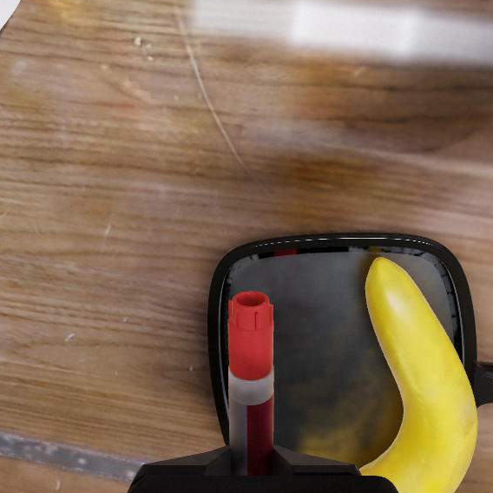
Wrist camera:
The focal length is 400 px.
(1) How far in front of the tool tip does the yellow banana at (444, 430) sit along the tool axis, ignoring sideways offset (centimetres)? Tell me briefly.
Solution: The yellow banana: 2.2cm.
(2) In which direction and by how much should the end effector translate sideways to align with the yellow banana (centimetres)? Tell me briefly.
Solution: Around 9.5cm to the right.
